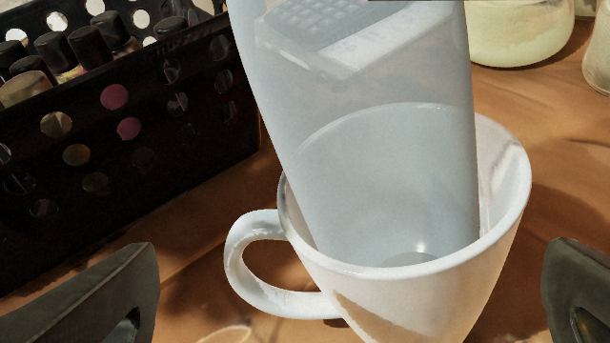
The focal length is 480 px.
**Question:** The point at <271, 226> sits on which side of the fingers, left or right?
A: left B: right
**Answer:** A: left

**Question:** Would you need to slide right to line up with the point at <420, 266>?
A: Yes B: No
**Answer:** A: Yes

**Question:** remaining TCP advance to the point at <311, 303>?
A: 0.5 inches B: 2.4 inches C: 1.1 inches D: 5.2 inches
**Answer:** B: 2.4 inches

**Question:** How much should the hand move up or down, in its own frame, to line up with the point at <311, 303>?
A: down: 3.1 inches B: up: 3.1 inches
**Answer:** A: down: 3.1 inches

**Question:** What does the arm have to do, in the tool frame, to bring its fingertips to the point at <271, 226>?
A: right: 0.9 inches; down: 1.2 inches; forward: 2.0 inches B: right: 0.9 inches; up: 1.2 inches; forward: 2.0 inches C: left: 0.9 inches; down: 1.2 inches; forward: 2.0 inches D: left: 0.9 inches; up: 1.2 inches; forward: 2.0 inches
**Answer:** C: left: 0.9 inches; down: 1.2 inches; forward: 2.0 inches

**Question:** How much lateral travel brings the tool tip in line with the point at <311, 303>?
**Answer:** left: 0.3 inches

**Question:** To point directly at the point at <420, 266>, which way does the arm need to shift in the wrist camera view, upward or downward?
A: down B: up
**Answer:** A: down

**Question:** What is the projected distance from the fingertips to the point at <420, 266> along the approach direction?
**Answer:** 0.6 inches

